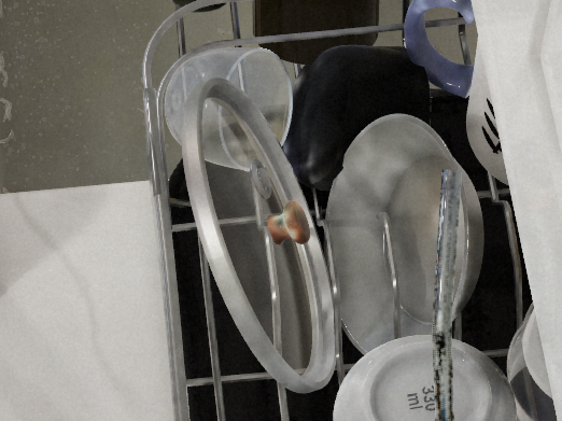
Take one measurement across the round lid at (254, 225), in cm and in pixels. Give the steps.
Actual span ~ 15.7 cm
Edge pixels: (206, 79), (310, 391)
Span in the image = sqrt((310 - 206)**2 + (391 - 79)**2) = 329 px
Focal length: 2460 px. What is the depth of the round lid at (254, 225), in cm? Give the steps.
Distance from the camera = focal length * actual span / span in the image = 2460 * 15.7 / 329 = 117.4 cm
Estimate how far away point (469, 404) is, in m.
1.109
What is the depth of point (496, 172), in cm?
126.8
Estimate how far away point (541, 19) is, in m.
0.831
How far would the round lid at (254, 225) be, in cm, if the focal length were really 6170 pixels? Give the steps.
Distance from the camera = focal length * actual span / span in the image = 6170 * 15.7 / 329 = 294.4 cm
